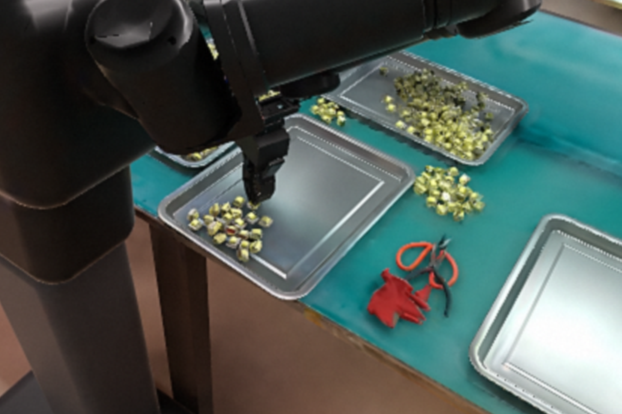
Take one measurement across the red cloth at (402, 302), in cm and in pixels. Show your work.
Real span ≈ 6.8 cm
Edge pixels: (374, 292), (420, 310)
Span in pixels = sqrt((420 - 374)^2 + (310 - 292)^2) = 49 px
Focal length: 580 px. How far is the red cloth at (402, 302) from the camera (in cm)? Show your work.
Distance = focal length * real span / span in pixels = 580 * 6.8 / 49 = 80.5 cm
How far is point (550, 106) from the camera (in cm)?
125.3
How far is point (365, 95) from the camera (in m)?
1.233
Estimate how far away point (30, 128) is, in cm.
49.5
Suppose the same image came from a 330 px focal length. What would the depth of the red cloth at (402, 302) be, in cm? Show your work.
Distance = focal length * real span / span in pixels = 330 * 6.8 / 49 = 45.8 cm
